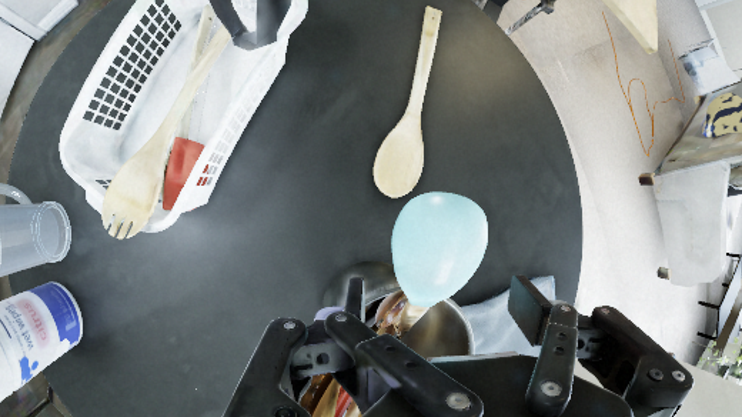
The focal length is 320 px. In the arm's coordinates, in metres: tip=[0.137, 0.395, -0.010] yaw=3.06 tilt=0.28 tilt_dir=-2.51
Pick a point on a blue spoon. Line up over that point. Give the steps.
Blue spoon: at (433, 236)
Spot straight below the gripper: (425, 279)
Error right in the image: about -0.001 m
Error up in the image: about 0.027 m
Image right, in the arm's axes = (cos(yaw), sin(yaw)) = (cos(3.06), sin(3.06)) = (-0.997, 0.082)
Image up, in the arm's axes = (-sin(yaw), cos(yaw)) = (-0.082, -0.997)
Move = error right * image right + error up * image up = -0.001 * (-0.997, 0.082) + 0.027 * (-0.082, -0.997) = (-0.001, -0.027) m
New position = tip + move = (0.137, 0.395) + (-0.001, -0.027) = (0.136, 0.368) m
Distance to move = sqrt((-0.001)^2 + (-0.027)^2) = 0.027 m
Lined up before the move (within 0.02 m)? 0.027 >= 0.02, so no
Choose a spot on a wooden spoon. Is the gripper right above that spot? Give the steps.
Wooden spoon: at (403, 169)
Spot straight below the gripper: (425, 279)
Error right in the image: about 0.053 m (as if seen from straight overhead; perspective puts the point's pixel left of the landing spot)
Error up in the image: about 0.087 m
Image right, in the arm's axes = (cos(yaw), sin(yaw)) = (cos(3.06), sin(3.06)) = (-0.997, 0.082)
Image up, in the arm's axes = (-sin(yaw), cos(yaw)) = (-0.082, -0.997)
Move = error right * image right + error up * image up = 0.053 * (-0.997, 0.082) + 0.087 * (-0.082, -0.997) = (-0.060, -0.082) m
New position = tip + move = (0.137, 0.395) + (-0.060, -0.082) = (0.077, 0.313) m
Distance to move = sqrt((-0.060)^2 + (-0.082)^2) = 0.102 m
Lined up (within 0.02 m)? 0.102 >= 0.02, so no
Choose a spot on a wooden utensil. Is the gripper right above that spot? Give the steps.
Wooden utensil: at (133, 182)
Spot straight below the gripper: (425, 279)
Error right in the image: about -0.251 m
Error up in the image: about 0.065 m
Image right, in the arm's axes = (cos(yaw), sin(yaw)) = (cos(3.06), sin(3.06)) = (-0.997, 0.082)
Image up, in the arm's axes = (-sin(yaw), cos(yaw)) = (-0.082, -0.997)
Move = error right * image right + error up * image up = -0.251 * (-0.997, 0.082) + 0.065 * (-0.082, -0.997) = (0.245, -0.085) m
New position = tip + move = (0.137, 0.395) + (0.245, -0.085) = (0.382, 0.310) m
Distance to move = sqrt(0.245^2 + (-0.085)^2) = 0.259 m
Lined up (within 0.02 m)? 0.259 >= 0.02, so no
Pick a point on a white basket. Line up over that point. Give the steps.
White basket: at (99, 149)
Spot straight below the gripper: (425, 279)
Error right in the image: about -0.346 m
Error up in the image: about 0.112 m
Image right, in the arm's axes = (cos(yaw), sin(yaw)) = (cos(3.06), sin(3.06)) = (-0.997, 0.082)
Image up, in the arm's axes = (-sin(yaw), cos(yaw)) = (-0.082, -0.997)
Move = error right * image right + error up * image up = -0.346 * (-0.997, 0.082) + 0.112 * (-0.082, -0.997) = (0.336, -0.140) m
New position = tip + move = (0.137, 0.395) + (0.336, -0.140) = (0.473, 0.255) m
Distance to move = sqrt(0.336^2 + (-0.140)^2) = 0.364 m
Lined up before the move (within 0.02 m)? 0.364 >= 0.02, so no
